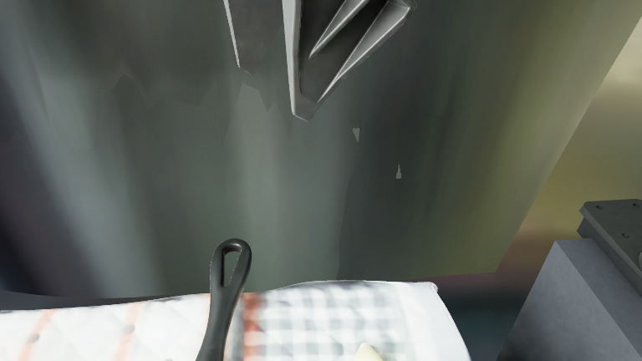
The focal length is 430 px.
depth of the black frying pan near (215, 329)
12.2 inches
the depth at point (395, 287)?
14.7 inches
From where this photo was taken, how far away is point (195, 346)?
12.8 inches
How far is the black frying pan near (215, 329) away from point (244, 254)?
2.7 inches
